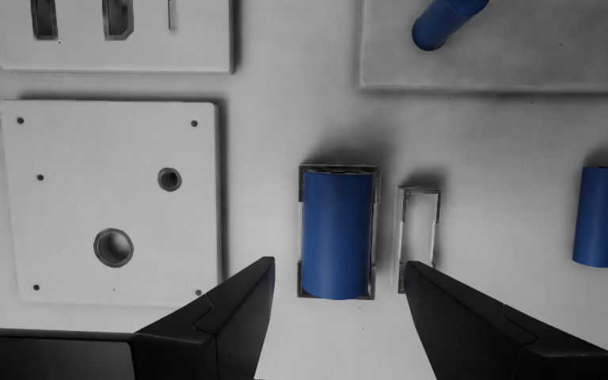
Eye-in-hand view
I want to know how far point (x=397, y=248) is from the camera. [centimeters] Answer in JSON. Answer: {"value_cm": 16.2}
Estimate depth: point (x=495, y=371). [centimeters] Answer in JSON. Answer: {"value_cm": 6.1}
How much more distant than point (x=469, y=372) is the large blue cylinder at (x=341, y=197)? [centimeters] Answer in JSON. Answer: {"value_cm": 6.3}
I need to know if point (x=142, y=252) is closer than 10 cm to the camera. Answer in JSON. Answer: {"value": false}
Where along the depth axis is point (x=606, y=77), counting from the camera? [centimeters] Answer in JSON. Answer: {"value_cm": 14.1}
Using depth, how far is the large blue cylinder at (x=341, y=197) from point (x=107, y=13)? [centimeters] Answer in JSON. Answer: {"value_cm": 14.5}
